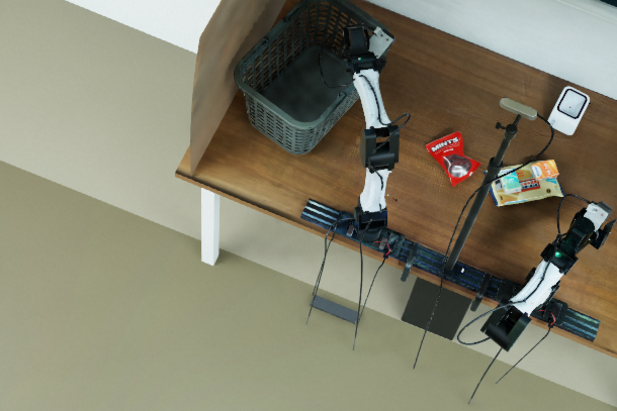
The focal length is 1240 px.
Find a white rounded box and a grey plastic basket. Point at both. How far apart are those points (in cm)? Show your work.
White rounded box: pixel (567, 115), depth ≈ 379.3 cm
Grey plastic basket: pixel (302, 90), depth ≈ 376.3 cm
Gap in the image plane ≈ 81.1 cm
Depth gap = 379.3 - 376.3 = 3.0 cm
Total distance = sqrt(gap in the image plane^2 + depth gap^2) = sqrt(81.1^2 + 3.0^2) = 81.2 cm
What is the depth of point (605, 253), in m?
3.640
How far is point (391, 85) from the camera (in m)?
3.845
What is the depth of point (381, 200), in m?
3.389
